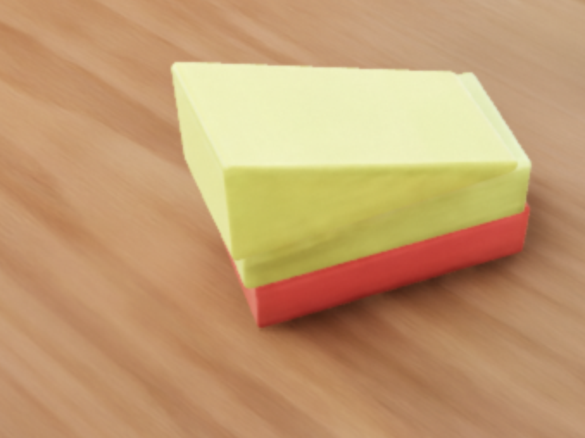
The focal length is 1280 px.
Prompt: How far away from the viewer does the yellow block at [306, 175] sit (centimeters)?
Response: 23.0 cm, roughly.

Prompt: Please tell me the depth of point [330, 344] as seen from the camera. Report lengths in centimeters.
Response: Close to 26.5 cm.

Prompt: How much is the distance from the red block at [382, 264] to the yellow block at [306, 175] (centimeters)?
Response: Around 4.2 cm, point to point.

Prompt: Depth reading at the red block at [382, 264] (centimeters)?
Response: I'd estimate 26.5 cm.

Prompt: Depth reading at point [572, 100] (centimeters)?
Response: That's 30.9 cm.

